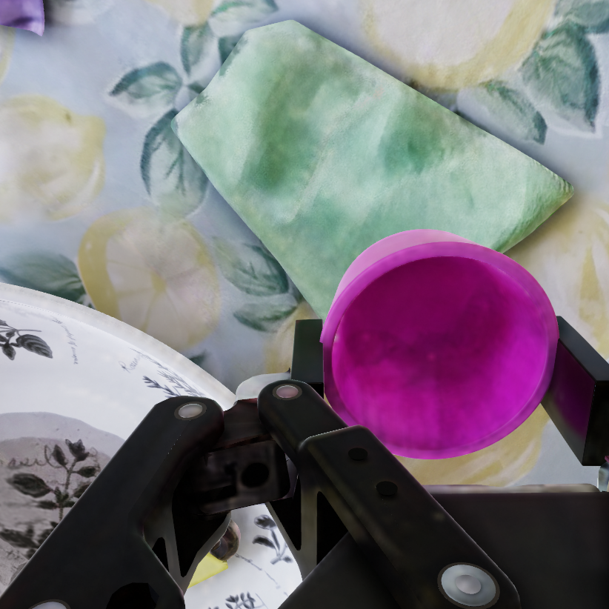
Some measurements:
Operator: please estimate depth for the green cloth at (353, 175)
Robot: ~266 mm.
Operator: Estimate the camera's range to the pink container at (434, 388).
Robot: ~181 mm.
Operator: Along the viewing direction, how far away is the point at (348, 353)?
Robot: ~175 mm.
Operator: What is the depth value of the point at (117, 301)?
Robot: ~314 mm.
Operator: Which lies at a shorter distance from the camera: the point at (505, 313) or the point at (210, 100)?
Robot: The point at (505, 313).
Operator: Compare the point at (124, 395) with the point at (96, 316): which one is closer to the camera?
Robot: The point at (96, 316).
